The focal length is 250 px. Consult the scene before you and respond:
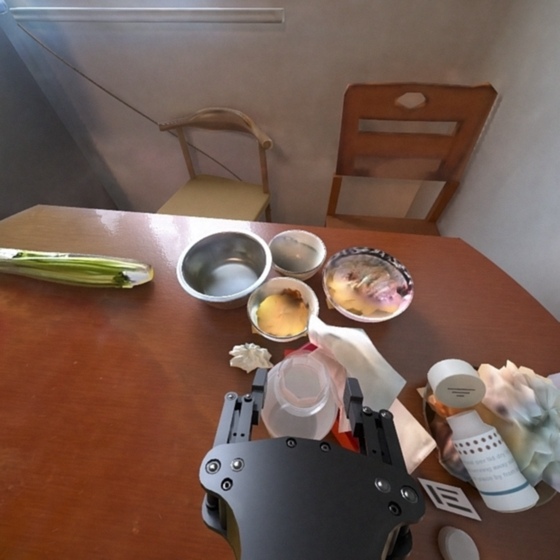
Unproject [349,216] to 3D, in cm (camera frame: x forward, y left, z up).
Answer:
(108.6, -30.2, 27.7)

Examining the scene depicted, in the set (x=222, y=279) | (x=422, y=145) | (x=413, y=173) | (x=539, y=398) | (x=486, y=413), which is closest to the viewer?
(x=539, y=398)

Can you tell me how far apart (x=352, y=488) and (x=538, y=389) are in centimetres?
32.0

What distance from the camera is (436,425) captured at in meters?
0.34

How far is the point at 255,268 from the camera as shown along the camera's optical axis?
1.698 feet

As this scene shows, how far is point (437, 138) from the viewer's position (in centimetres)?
84.4

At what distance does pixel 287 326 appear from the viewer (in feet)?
1.34

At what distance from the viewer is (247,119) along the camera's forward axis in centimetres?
101.1

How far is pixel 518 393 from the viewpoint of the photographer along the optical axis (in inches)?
11.10

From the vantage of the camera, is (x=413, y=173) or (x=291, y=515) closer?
(x=291, y=515)

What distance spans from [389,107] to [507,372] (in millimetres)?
841

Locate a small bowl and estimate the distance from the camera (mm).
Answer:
(268,309), 427 mm

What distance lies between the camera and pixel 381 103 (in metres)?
0.80

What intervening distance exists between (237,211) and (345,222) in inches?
18.60

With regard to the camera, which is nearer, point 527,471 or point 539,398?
point 527,471

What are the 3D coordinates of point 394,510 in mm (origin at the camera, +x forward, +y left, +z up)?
(95, -43, -88)

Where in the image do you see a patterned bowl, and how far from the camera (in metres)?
[384, 293], 0.433 metres

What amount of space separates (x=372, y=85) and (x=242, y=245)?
0.70 m

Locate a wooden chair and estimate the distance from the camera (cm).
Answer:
(415,154), 87.9 cm

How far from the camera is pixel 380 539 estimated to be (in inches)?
3.36

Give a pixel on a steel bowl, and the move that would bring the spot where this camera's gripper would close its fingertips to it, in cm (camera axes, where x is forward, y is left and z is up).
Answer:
[225,275], offset (34.4, 12.8, 8.2)
